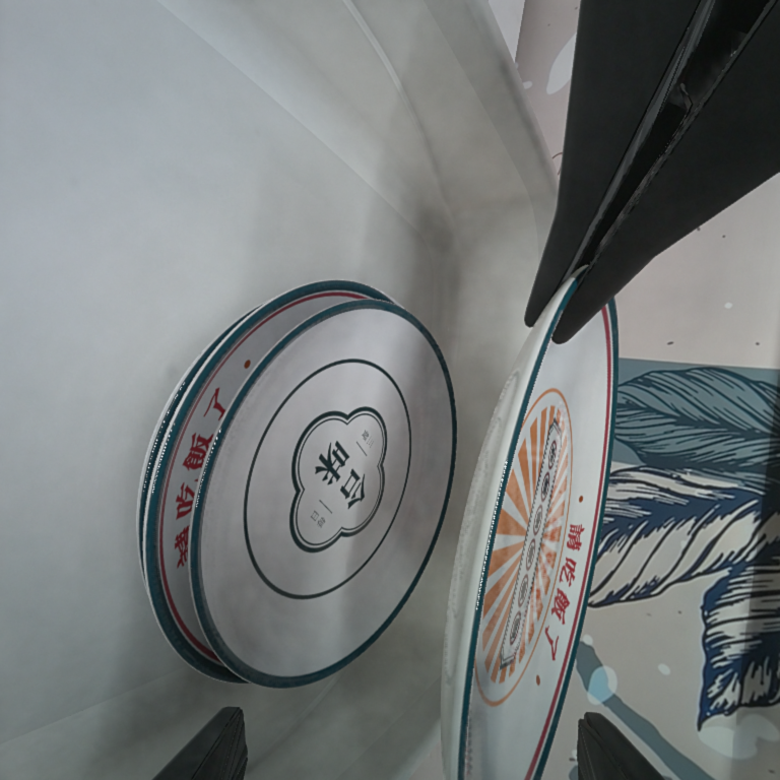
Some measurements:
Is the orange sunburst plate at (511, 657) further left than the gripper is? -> No.
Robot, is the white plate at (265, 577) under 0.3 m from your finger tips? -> Yes.
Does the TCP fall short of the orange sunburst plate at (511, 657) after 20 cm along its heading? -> No.
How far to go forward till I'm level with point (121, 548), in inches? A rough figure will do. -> 3
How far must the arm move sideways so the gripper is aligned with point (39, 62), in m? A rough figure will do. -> 0.11 left
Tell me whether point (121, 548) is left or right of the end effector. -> left
